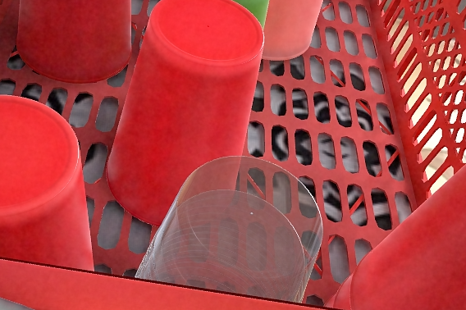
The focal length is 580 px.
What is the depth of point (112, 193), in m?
0.316
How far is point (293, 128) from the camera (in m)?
0.382
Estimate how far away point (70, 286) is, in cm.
12.8
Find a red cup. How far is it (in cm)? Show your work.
Pixel: (148, 169)
Edges: (127, 93), (247, 128)
Size in the image = √((247 - 127)² + (128 - 93)²) = 125 px
True size ≈ 6.0 cm
Depth = focal length × true size / size in the image = 580 × 6.0 / 125 = 27.8 cm
